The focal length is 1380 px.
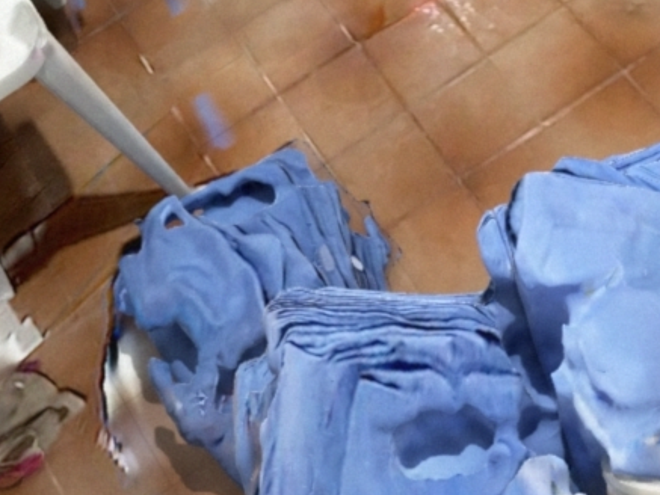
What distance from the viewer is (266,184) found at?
2.712 metres

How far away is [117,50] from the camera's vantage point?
3.119 m

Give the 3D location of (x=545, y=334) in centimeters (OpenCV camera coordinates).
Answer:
(30.2, 12.1, 193.1)

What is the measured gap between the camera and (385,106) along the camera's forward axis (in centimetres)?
292.1

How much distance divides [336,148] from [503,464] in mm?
1174

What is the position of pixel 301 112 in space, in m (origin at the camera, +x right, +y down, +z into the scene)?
(-0.061, -0.289, 2.959)

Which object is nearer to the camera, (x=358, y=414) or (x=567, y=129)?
(x=358, y=414)

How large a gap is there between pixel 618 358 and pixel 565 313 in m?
0.130

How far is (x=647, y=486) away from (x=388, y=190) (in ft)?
4.222

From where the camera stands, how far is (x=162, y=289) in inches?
99.46

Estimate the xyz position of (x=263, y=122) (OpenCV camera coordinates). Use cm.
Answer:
(-14.3, -26.7, 296.8)

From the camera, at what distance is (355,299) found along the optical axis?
6.389 ft

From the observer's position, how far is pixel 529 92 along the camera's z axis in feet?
9.394

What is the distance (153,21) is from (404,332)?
1478 millimetres

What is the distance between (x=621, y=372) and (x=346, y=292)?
509 mm

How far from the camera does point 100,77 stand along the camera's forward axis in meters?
3.100

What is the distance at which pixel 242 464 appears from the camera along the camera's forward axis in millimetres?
2064

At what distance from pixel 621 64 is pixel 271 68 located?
748 millimetres

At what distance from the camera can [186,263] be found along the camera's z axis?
8.325 ft
